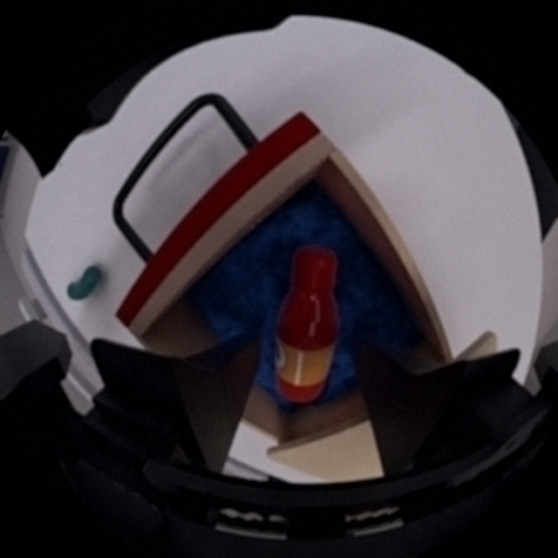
- Checking: how far is the drawer located at (207,241) from my camera right now (centimeters)?
- 6.3 centimetres
- Which is further into the scene, the green toy cucumber located at (84,288) or pixel (166,71)?
- the green toy cucumber located at (84,288)
- Which of pixel (360,503) and pixel (292,378) is at the greater distance from the camera?
- pixel (292,378)
- If I'm looking through this camera, how far away is pixel (55,197) (centimeters)?
- 14.6 centimetres
- I'd like the distance from the camera to pixel (372,180). Give it in centimeters.
- 13.6 centimetres
- How far is pixel (375,78) from me, looking through this camera (centimeters)?
- 10.3 centimetres
